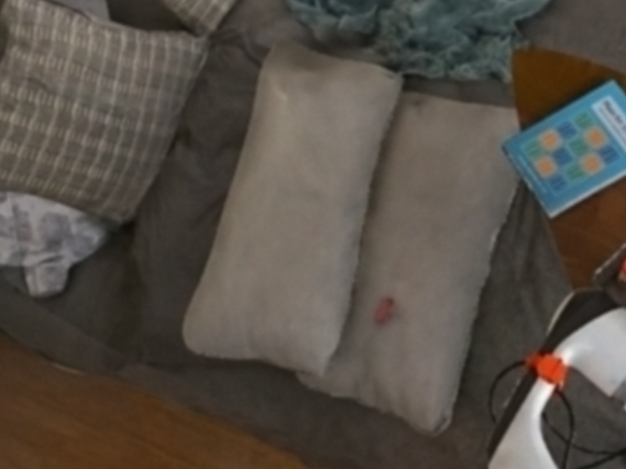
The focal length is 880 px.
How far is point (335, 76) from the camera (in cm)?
207.0
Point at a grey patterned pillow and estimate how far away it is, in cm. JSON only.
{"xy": [84, 107], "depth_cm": 205.8}
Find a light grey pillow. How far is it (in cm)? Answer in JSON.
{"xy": [288, 227], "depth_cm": 187.5}
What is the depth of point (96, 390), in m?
2.680
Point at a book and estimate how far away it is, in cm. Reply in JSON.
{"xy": [601, 131], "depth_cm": 155.8}
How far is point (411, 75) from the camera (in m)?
2.235
